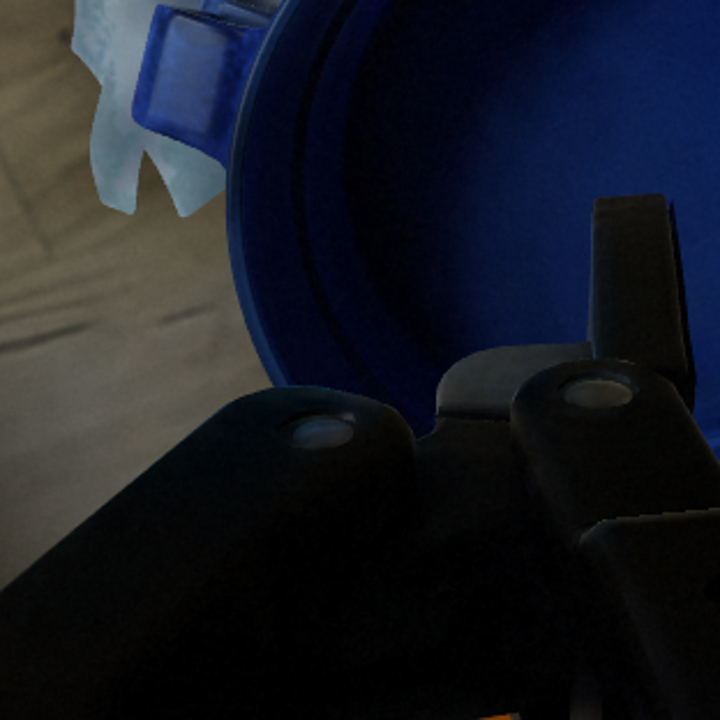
How far is the point at (3,460) to the point at (86,631), in cm? Just the number.
28
Could you tell me how far apart the point at (5,234) and the point at (266,98) really are, in cm? Just the number.
11
Say the depth of the point at (3,460). Answer in cm. Just the number.
37
From the camera's point of view, how much farther is the point at (363,645) than the point at (86,631), in cm? Just the number.
2
